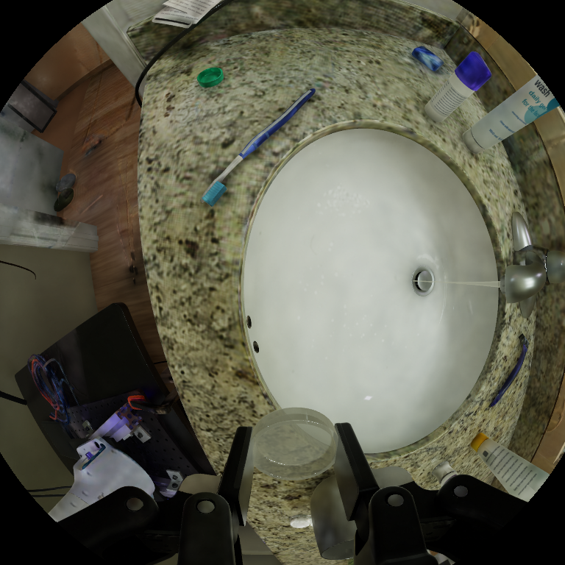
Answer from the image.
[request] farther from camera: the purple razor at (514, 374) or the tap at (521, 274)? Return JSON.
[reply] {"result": "purple razor"}
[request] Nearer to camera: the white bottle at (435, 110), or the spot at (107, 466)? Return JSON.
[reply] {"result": "white bottle at (435, 110)"}
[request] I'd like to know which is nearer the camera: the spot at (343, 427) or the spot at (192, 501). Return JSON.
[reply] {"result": "spot at (192, 501)"}
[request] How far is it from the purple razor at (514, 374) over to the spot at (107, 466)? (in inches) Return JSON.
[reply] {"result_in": 27.1}
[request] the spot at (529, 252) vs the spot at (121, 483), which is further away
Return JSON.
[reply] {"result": "spot at (121, 483)"}
